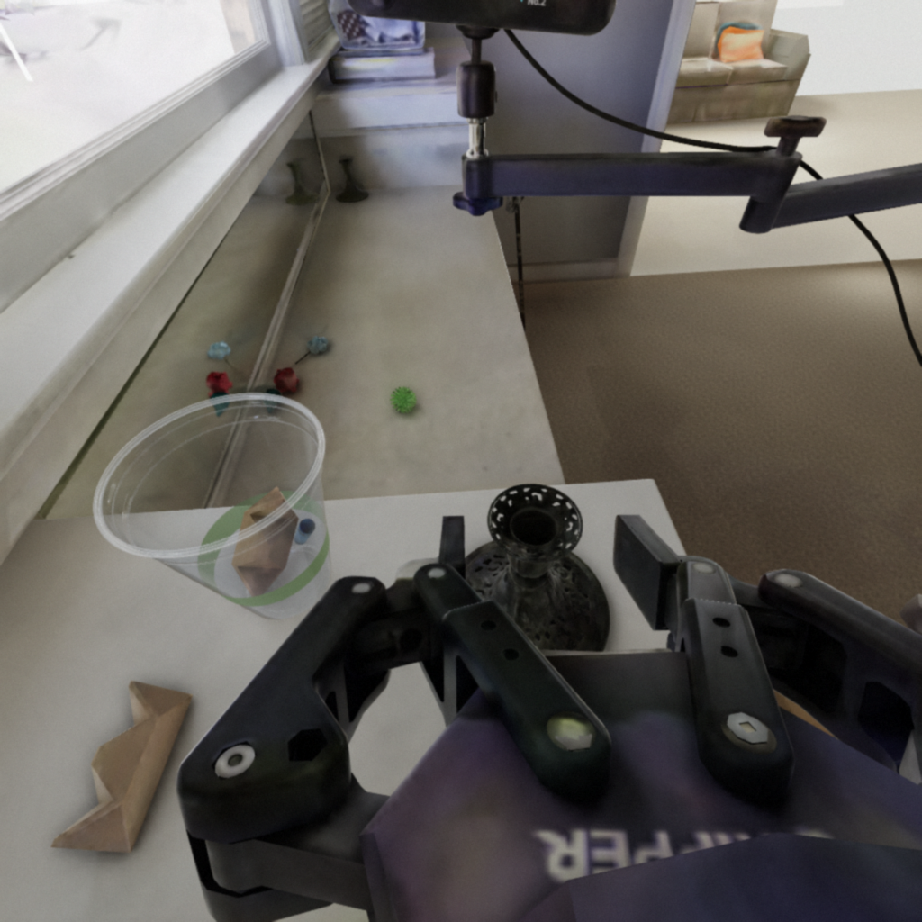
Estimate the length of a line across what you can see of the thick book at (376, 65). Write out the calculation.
True span ~ 29.5 cm
Opposite edges: (327, 68), (433, 62)
Apparent span = sqrt((433 - 327)**2 + (68 - 62)**2) = 106 px
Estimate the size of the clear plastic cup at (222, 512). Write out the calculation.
True span ~ 9.5 cm
Opposite edges: (191, 579), (279, 396)
Apparent span = sqrt((279 - 191)**2 + (579 - 396)**2) = 203 px
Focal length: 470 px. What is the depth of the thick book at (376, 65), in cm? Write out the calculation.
Depth = focal length * true span / apparent span = 470 * 29.5 / 106 = 130.8 cm
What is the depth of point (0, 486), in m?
0.309
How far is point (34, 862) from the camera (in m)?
0.205
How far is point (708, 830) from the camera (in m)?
0.060
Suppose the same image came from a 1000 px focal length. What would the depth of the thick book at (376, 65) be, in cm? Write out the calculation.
Depth = focal length * true span / apparent span = 1000 * 29.5 / 106 = 278.3 cm
